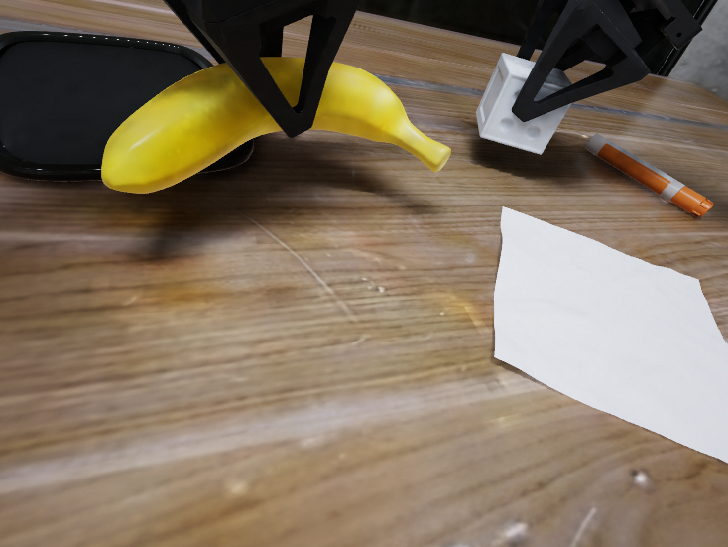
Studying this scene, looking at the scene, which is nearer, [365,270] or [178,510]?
[178,510]

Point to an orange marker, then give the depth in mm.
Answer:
(643,176), 393 mm

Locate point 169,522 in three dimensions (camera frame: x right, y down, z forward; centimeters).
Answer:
(-5.8, 7.4, 11.9)

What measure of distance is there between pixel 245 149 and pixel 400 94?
22.1 cm

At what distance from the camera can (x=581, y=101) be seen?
0.567 metres

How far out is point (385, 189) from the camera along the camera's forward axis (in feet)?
0.910

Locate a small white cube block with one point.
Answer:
(527,134)

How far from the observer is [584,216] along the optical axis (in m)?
0.323

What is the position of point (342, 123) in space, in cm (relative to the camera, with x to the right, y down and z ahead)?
(-1.2, -8.4, 22.3)

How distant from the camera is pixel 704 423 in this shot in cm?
19.9

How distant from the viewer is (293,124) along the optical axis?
0.661 feet

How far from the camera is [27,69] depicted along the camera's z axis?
0.849ft

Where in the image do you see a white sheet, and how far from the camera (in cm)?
(662, 334), 23.8 cm

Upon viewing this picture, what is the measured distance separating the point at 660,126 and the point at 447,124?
15.79 inches

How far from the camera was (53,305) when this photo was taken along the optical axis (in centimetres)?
15.7

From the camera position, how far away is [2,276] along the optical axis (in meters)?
0.160

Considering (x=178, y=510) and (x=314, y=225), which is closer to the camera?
(x=178, y=510)

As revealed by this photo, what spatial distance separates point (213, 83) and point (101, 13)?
31.3 centimetres

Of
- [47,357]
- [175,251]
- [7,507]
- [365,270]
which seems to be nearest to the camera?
[7,507]

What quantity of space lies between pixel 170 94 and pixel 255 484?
0.148 metres

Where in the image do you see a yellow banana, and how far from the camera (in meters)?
(203, 115), 0.158 meters
